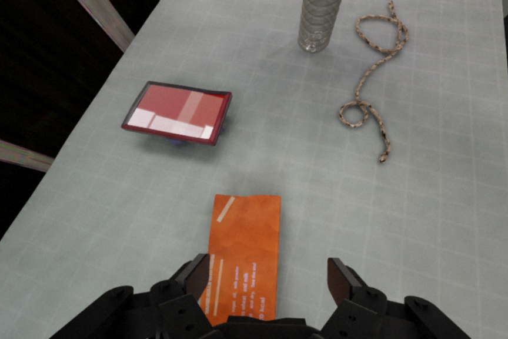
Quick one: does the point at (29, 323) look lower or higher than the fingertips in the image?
lower
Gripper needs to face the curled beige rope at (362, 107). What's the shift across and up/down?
15.6 cm to the right / 18.2 cm up
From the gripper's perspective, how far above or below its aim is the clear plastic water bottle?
30.7 cm up
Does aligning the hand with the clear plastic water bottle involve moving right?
yes
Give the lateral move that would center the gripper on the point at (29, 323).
31.0 cm to the left
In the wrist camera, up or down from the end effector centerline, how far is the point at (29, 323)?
12.4 cm down
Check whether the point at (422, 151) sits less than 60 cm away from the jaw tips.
yes
